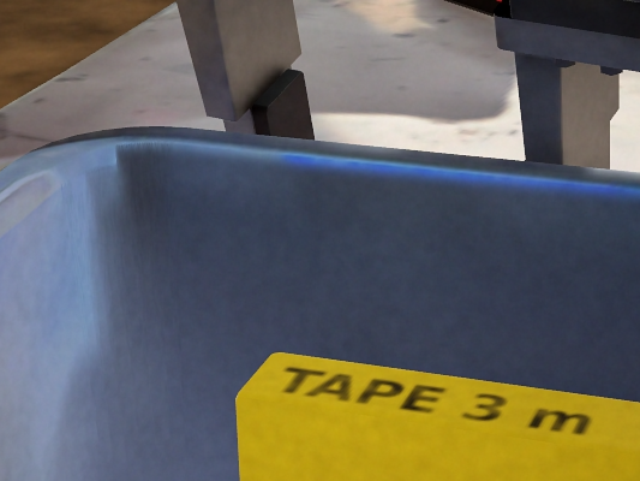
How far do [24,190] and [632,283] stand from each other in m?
0.090

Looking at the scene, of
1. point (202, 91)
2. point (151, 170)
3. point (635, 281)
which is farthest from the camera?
point (202, 91)

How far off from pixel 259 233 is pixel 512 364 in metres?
0.044

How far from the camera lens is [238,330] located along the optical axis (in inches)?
13.32

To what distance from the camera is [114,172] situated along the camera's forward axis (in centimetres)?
33.4

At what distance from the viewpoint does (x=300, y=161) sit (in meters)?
0.328

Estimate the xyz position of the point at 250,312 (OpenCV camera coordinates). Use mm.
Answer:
(-11, 11, 337)

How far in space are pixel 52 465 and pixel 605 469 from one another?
86 mm

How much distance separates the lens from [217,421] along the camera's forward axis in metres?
0.344

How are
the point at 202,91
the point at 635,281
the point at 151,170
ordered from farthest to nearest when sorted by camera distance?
the point at 202,91
the point at 151,170
the point at 635,281

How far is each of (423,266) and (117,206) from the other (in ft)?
0.162

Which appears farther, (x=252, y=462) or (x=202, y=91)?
(x=202, y=91)

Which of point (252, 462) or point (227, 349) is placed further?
point (227, 349)

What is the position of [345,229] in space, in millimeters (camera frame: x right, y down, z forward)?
(4, -2, 327)

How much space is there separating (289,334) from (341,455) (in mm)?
31

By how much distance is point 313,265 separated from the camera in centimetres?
33.1

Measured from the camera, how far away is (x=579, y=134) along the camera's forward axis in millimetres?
360

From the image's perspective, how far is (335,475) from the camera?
1.022 ft

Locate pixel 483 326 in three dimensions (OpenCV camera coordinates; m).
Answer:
(0.025, 0.013, 0.324)

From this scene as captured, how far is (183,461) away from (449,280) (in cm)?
5.7

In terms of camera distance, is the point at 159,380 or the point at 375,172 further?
the point at 159,380

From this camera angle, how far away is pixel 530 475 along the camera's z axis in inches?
11.81

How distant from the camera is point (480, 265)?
32.1cm
